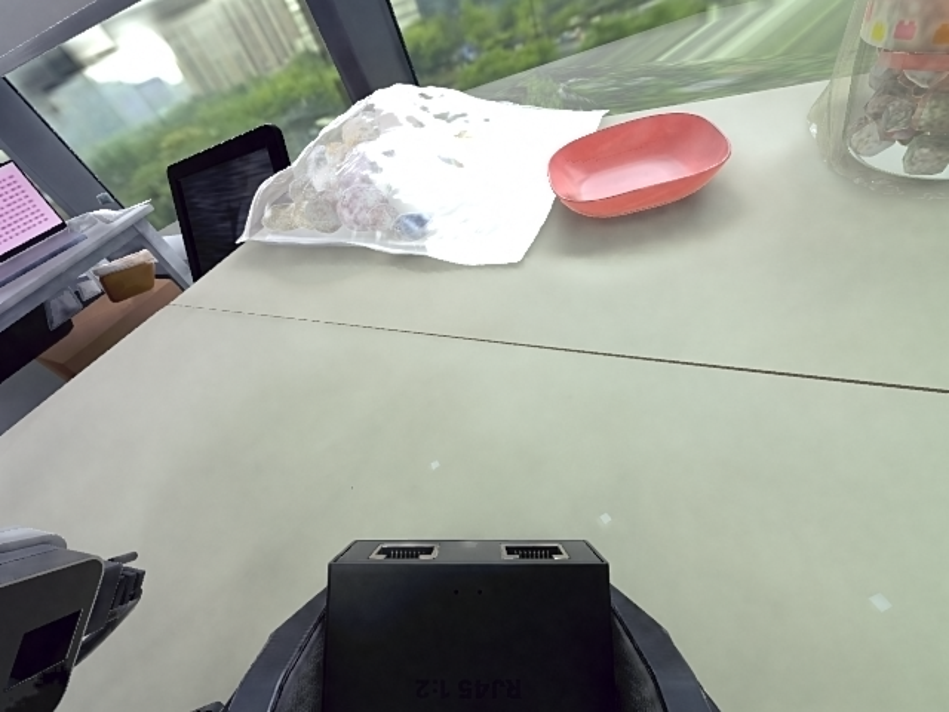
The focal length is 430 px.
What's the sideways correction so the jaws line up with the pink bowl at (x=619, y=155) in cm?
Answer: 14.4 centimeters to the right.
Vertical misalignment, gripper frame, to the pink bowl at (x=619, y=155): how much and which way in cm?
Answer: 11.0 centimeters up.
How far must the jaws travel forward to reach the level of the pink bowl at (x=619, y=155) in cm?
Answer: Around 39.6 centimeters.
